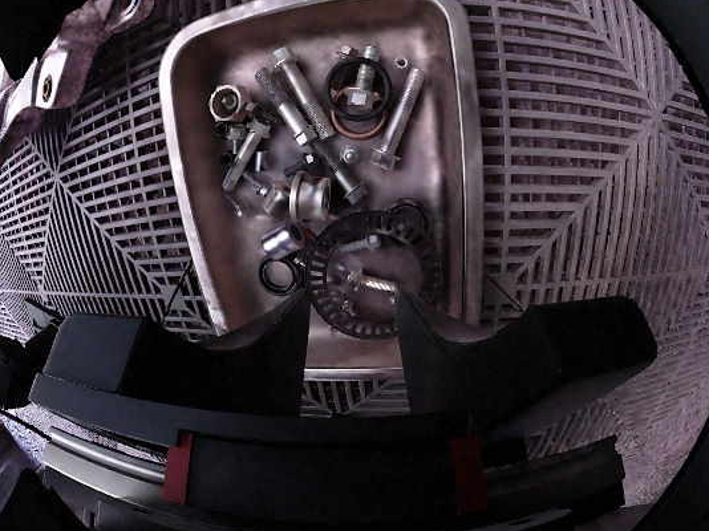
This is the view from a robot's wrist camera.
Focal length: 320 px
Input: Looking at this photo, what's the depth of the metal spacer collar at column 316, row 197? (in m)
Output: 0.181 metres
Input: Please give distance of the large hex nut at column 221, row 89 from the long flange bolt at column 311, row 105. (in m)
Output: 0.063 metres
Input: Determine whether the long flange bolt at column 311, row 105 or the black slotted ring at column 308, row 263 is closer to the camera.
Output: the long flange bolt
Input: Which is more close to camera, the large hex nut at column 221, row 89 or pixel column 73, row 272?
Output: the large hex nut at column 221, row 89
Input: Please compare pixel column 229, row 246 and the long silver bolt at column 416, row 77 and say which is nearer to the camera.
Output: the long silver bolt at column 416, row 77
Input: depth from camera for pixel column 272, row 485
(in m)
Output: 0.024 metres
